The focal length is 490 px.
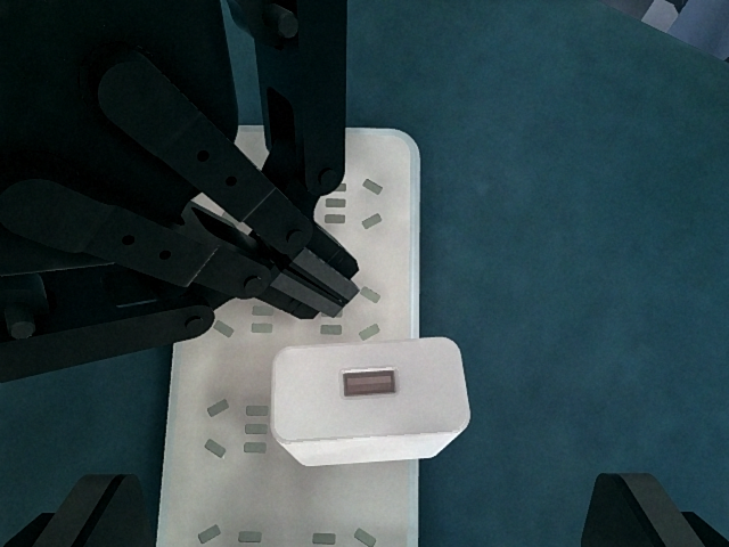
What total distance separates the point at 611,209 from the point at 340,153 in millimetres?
150

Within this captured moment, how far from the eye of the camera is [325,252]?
15.3 centimetres

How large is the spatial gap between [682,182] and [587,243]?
5.4 centimetres

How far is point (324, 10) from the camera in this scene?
0.103m

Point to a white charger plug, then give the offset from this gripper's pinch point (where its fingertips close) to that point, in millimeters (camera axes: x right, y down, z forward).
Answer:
(355,418), offset (-3, -3, 39)

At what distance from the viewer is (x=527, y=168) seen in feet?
0.735

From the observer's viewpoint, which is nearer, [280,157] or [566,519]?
[280,157]

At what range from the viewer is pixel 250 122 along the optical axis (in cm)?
22.7

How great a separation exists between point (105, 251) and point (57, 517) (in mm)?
52

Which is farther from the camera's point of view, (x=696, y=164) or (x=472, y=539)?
(x=696, y=164)

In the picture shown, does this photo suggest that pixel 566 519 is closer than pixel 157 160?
No

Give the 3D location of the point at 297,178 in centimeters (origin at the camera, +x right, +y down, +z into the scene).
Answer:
(-1.8, -2.5, 13.0)

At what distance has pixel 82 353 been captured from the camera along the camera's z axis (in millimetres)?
118

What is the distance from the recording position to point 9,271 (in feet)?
0.325

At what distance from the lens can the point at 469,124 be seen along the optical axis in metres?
0.227

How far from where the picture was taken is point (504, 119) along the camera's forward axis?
0.228 m

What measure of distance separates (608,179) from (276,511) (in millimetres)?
197

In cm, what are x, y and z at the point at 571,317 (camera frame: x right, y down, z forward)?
(9.0, 1.9, 21.3)
